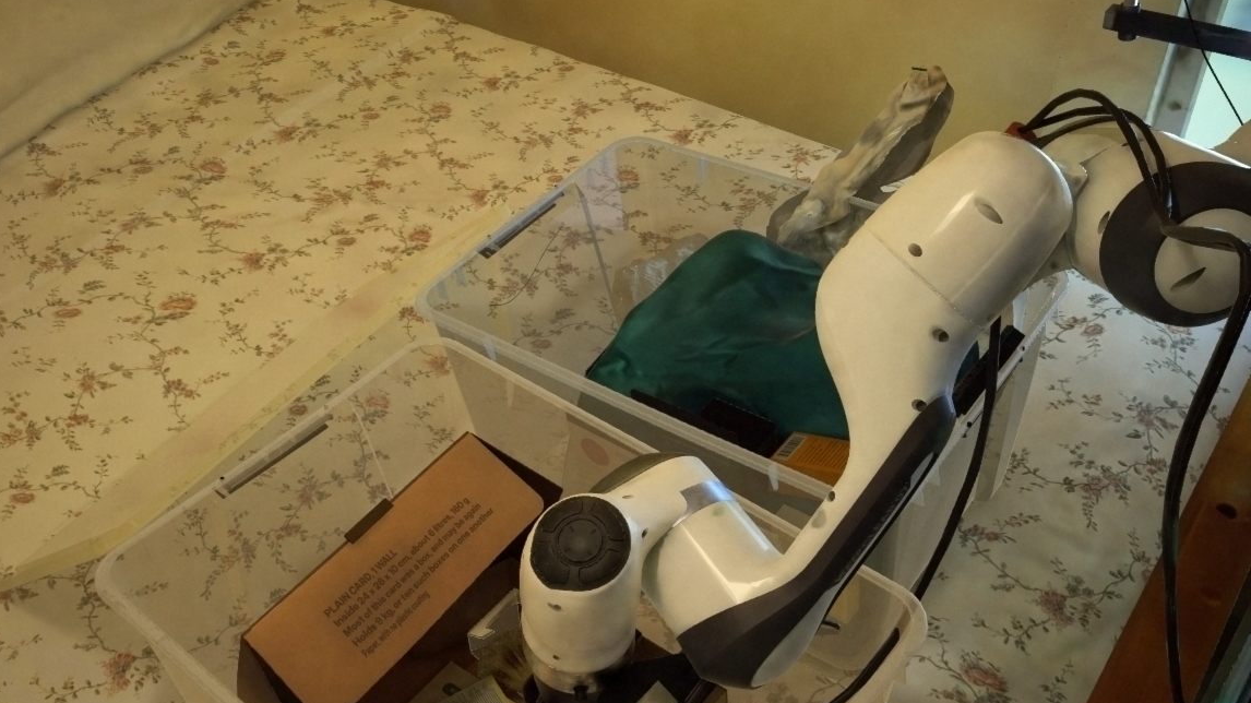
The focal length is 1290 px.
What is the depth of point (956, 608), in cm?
125.7
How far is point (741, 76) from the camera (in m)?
2.263
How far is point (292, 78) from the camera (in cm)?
209.0
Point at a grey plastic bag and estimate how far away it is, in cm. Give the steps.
Pixel: (915, 103)
Edge pixels: (795, 253), (948, 82)
Size in pixels = sqrt((948 - 795)^2 + (253 - 82)^2) = 229 px
True size ≈ 22.8 cm
Distance from the camera = focal length * true size / size in pixels = 1290 * 22.8 / 229 = 128.4 cm
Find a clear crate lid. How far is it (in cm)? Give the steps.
Pixel: (173, 466)
Edge pixels: (33, 580), (503, 203)
Size in pixels = sqrt((503 - 33)^2 + (580 - 203)^2) = 603 px
True size ≈ 59.9 cm
Distance from the camera = focal length * true size / size in pixels = 1290 * 59.9 / 603 = 128.1 cm
